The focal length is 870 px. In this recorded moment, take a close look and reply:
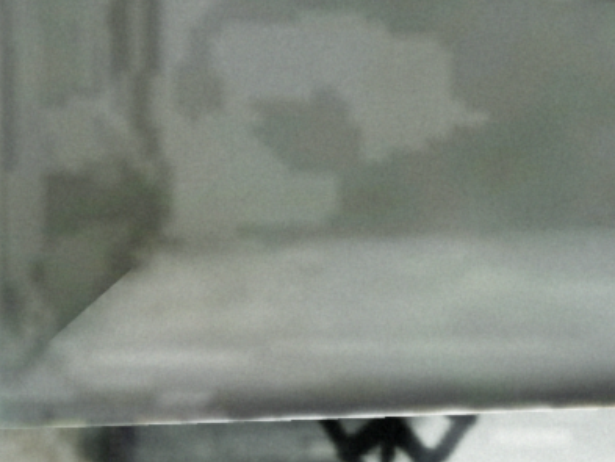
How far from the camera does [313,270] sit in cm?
4.0

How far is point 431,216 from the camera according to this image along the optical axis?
4.1 centimetres

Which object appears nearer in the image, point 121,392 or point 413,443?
point 121,392

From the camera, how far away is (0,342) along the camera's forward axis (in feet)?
0.12

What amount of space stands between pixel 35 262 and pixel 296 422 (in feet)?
0.18

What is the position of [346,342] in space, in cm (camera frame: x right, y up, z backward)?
(0.2, -0.5, -3.7)

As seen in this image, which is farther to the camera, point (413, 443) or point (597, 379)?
point (413, 443)

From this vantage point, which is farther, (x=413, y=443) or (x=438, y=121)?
(x=413, y=443)

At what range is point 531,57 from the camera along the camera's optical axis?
0.133 feet

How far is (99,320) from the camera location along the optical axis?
39 millimetres

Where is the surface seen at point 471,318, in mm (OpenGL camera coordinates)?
(7, -4, -38)

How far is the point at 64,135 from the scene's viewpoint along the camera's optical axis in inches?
1.53

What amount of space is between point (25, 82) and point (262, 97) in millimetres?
10

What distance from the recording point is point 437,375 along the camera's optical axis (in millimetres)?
36

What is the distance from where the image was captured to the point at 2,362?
0.04m

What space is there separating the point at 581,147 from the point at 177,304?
0.02 m

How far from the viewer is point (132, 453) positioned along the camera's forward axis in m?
0.09

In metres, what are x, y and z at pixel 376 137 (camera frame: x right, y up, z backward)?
(0.003, 0.004, -0.041)
